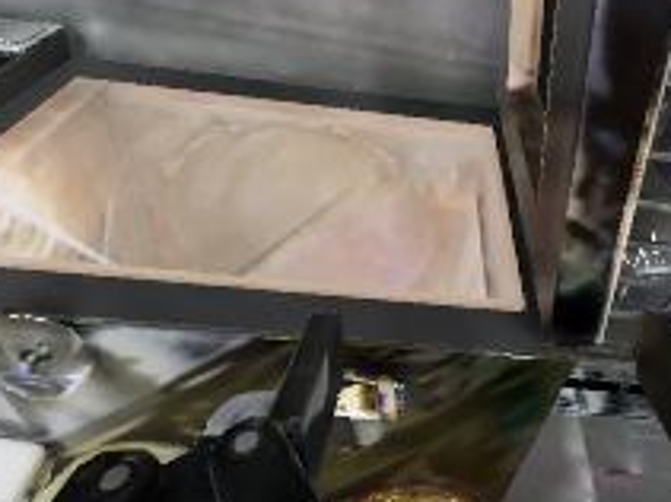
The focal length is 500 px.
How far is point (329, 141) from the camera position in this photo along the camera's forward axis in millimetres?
481

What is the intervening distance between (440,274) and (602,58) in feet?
1.56

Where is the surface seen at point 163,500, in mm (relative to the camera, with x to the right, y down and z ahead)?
(-24, 37, 96)

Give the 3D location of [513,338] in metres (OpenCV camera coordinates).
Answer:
(0.112, 0.047, 0.291)

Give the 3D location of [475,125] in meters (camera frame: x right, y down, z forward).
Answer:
(0.144, -0.128, 0.448)

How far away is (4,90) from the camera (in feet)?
1.49

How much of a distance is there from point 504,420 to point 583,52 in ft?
0.85

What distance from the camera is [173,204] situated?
570 millimetres

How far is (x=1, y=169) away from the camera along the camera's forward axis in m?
0.40

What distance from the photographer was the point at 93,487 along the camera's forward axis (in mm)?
94

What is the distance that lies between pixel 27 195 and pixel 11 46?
0.14 meters

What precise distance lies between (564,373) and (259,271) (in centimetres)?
41.4

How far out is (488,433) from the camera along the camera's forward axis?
35.4 centimetres

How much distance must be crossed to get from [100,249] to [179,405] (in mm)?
242

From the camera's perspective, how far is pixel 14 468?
41.3 cm

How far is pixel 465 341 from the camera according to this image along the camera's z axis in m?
0.29

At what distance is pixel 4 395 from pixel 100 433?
0.207 ft

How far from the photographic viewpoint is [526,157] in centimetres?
31.2
